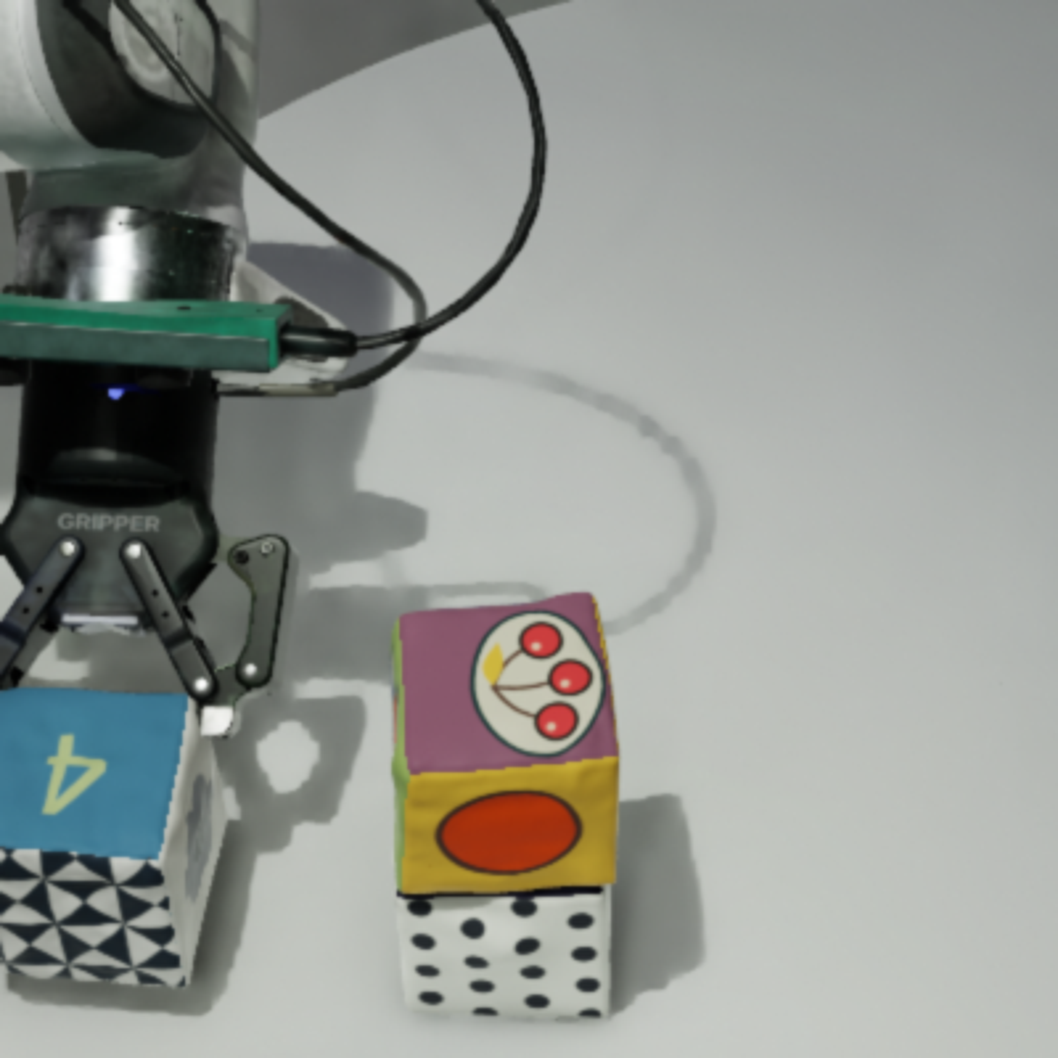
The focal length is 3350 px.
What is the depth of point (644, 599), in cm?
144.6
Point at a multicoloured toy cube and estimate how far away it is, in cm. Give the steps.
Location: (527, 683)
Edges: (501, 606), (508, 891)
Size in the image = √((508 − 501)² + (891 − 606)²) = 285 px
Actual size ≈ 10.5 cm
Distance = focal length × actual size / size in the image = 3350 × 10.5 / 285 = 123.4 cm
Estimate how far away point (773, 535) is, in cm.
147.7
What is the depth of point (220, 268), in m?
1.277
